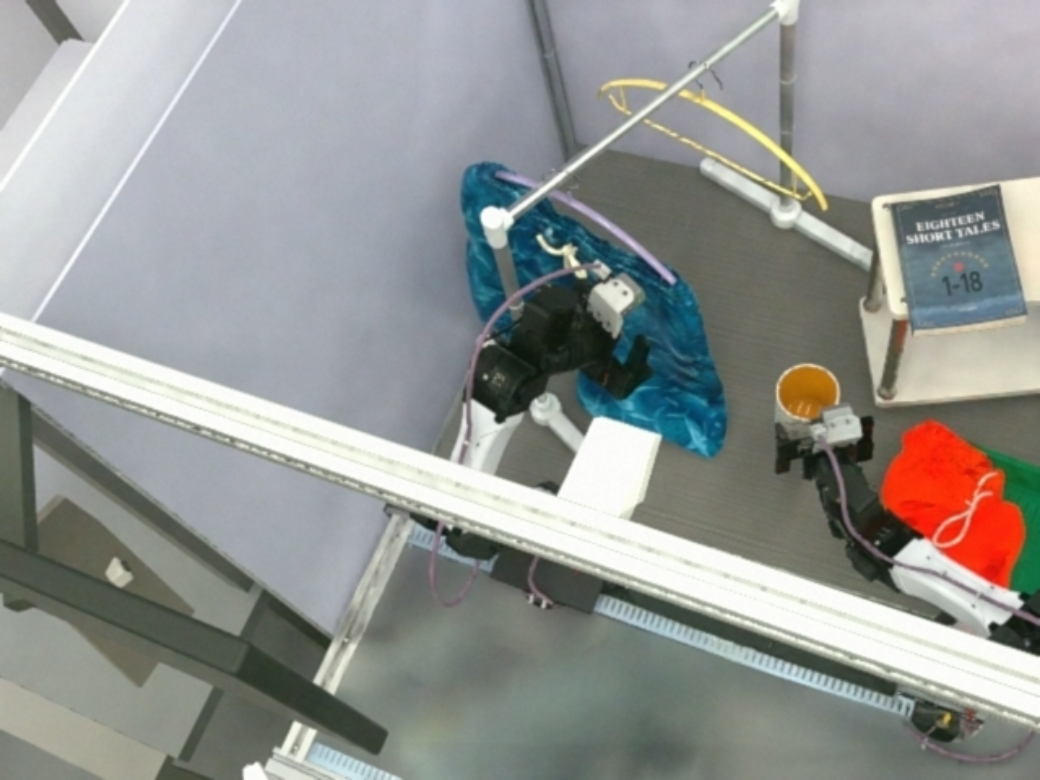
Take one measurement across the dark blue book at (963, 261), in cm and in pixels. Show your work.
Actual span ≈ 14.7 cm
Opposite edges: (902, 273), (1013, 253)
Apparent span = √((1013 − 902)² + (273 − 253)²) = 113 px
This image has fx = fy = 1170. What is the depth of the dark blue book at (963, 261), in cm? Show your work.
Distance = focal length × actual span ÷ apparent span = 1170 × 14.7 ÷ 113 = 152.2 cm
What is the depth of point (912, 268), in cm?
162.4
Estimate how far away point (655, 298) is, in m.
1.713
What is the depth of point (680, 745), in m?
1.754
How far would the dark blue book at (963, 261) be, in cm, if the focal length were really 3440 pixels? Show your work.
Distance = focal length × actual span ÷ apparent span = 3440 × 14.7 ÷ 113 = 447.5 cm
